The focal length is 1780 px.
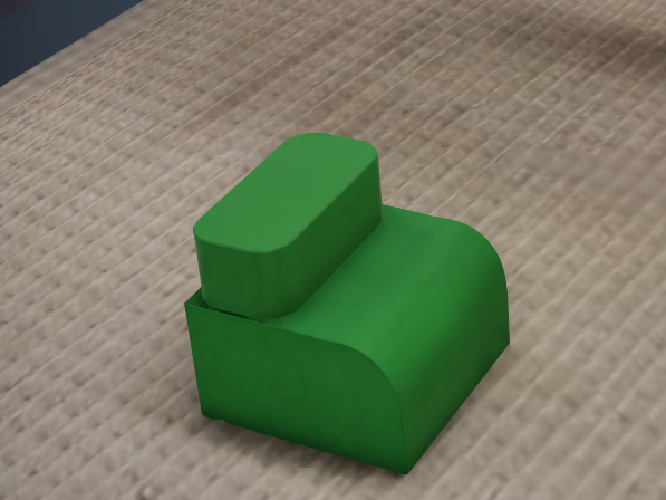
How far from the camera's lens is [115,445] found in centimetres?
47.0

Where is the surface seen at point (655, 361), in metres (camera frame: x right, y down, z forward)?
(0.088, 0.030, 0.485)

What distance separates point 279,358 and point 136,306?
0.083 meters

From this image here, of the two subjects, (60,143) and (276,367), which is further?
(60,143)

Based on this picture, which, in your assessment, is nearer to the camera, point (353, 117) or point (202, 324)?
point (202, 324)

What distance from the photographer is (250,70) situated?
64.5 centimetres

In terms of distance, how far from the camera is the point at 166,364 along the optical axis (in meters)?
0.500

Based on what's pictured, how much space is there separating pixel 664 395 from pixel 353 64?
0.217 m

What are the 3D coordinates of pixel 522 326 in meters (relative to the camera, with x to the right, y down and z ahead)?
(0.054, 0.022, 0.504)

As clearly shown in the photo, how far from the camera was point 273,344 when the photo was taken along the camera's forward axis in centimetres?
45.2

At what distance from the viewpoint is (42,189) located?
583 millimetres

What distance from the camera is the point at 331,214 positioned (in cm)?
45.9

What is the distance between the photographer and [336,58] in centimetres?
64.8

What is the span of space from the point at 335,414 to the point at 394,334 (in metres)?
0.027

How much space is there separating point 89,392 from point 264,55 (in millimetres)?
202

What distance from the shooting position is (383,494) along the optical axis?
1.469ft

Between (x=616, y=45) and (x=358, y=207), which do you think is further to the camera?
(x=616, y=45)
